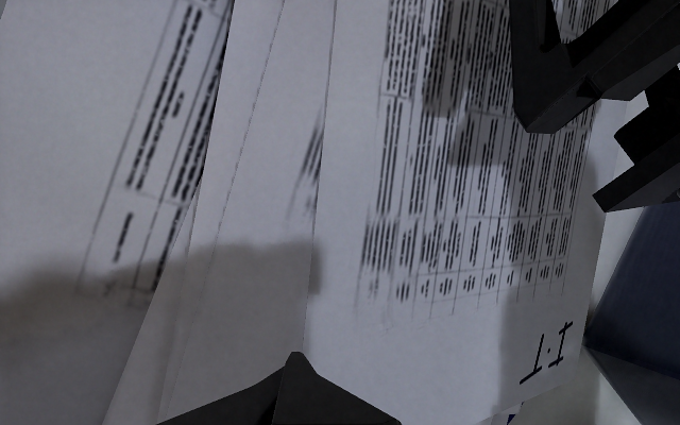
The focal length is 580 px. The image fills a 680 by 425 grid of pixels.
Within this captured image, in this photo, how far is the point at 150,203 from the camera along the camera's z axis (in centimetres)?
16.6

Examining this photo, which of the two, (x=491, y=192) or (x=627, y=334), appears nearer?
(x=491, y=192)

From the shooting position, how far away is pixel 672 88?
22.2cm

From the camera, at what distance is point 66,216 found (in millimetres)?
152

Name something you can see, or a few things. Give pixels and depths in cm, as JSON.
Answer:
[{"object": "printed sheet", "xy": [261, 316], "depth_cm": 19.1}]

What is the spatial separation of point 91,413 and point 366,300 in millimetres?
99

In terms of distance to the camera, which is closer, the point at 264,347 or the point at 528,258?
the point at 264,347

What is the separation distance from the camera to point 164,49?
160 mm

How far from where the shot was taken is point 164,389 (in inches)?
6.88

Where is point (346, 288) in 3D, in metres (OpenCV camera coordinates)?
(0.002, 0.028, 0.211)

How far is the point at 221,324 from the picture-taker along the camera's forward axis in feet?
0.595

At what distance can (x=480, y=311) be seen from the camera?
0.891 ft

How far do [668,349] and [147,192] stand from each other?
0.324m

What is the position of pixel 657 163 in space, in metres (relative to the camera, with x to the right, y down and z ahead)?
(0.079, -0.012, 0.145)

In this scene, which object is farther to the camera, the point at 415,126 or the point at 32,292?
the point at 415,126

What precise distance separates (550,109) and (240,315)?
111mm

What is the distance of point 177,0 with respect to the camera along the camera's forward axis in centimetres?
15.9

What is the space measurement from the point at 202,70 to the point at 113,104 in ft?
0.091
